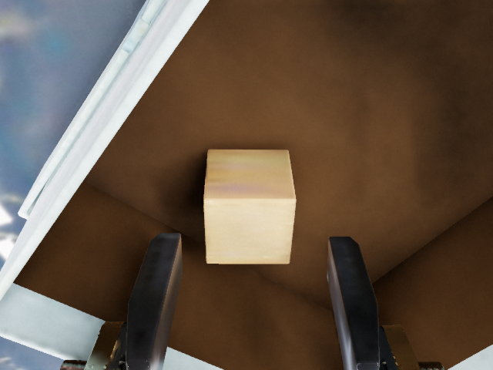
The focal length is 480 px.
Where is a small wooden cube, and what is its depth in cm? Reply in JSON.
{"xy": [260, 226], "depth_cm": 15.8}
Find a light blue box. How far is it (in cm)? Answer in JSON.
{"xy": [100, 89], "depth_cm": 13.3}
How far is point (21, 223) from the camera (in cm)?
20.8
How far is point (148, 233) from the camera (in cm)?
18.7
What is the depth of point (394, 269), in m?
0.21
